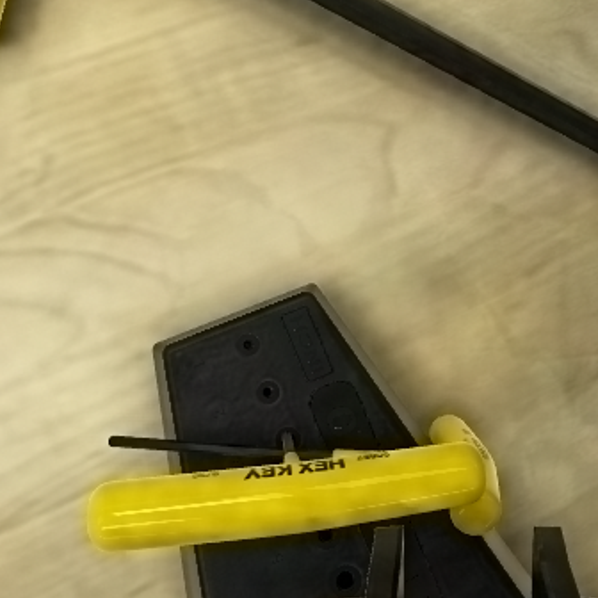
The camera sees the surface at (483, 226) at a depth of 10.5 inches.
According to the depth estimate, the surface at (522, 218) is 10.6 inches from the camera.
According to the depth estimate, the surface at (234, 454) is 9.3 inches from the camera.
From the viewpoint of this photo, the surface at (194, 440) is 9.4 inches away.
